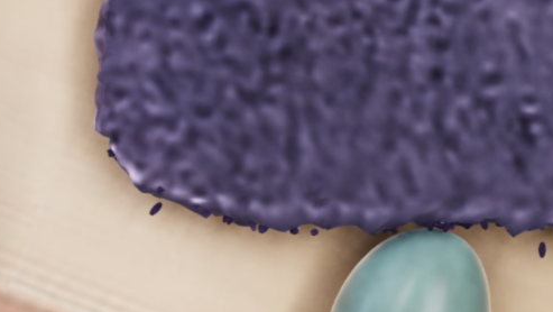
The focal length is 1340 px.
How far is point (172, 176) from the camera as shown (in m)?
0.174

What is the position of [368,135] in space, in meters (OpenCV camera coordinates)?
(0.012, -0.003, 0.170)

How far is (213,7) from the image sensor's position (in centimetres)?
16.9

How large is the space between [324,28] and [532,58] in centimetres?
2.7

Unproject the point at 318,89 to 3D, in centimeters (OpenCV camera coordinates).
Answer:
(0.5, -0.9, 17.0)

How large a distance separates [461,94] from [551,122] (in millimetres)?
12

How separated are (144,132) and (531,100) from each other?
50 mm

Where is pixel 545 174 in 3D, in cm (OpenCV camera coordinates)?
(3.5, 0.2, 17.0)

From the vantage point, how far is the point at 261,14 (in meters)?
0.169

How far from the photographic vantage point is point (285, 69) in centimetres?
17.0

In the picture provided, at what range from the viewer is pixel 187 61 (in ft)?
0.560

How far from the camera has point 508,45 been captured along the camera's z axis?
0.550 feet

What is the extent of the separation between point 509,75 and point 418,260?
0.026 m

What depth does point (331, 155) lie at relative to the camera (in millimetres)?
171

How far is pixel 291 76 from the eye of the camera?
0.170 metres

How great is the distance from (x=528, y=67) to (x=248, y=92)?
0.036 meters

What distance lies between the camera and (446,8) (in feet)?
0.550
